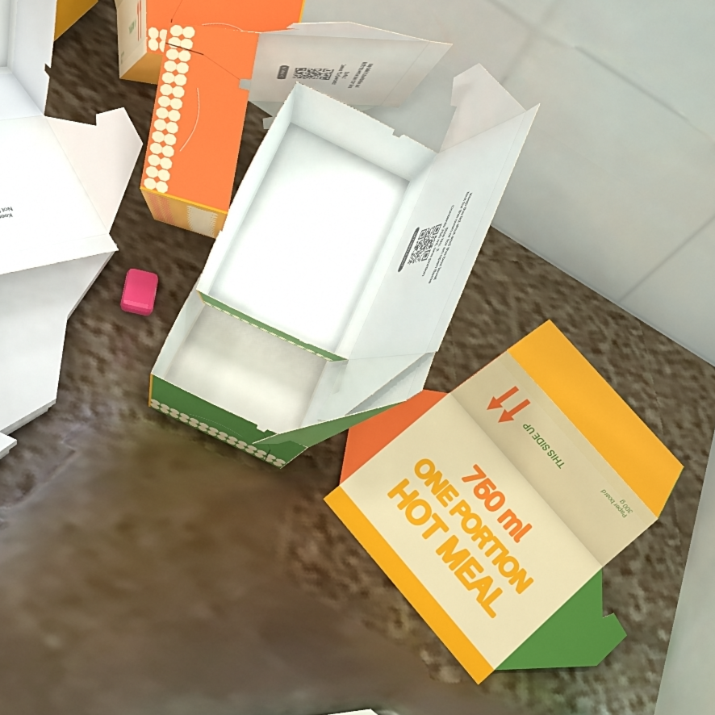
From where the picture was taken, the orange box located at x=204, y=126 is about 56 cm away.
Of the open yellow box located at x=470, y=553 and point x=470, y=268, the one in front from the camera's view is point x=470, y=268.
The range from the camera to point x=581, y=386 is 69 cm.
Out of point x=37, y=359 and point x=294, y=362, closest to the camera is point x=37, y=359.
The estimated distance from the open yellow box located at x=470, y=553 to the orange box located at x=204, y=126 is 34 cm.
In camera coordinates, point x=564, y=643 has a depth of 64 cm.
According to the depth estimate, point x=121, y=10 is 73 cm from the camera.
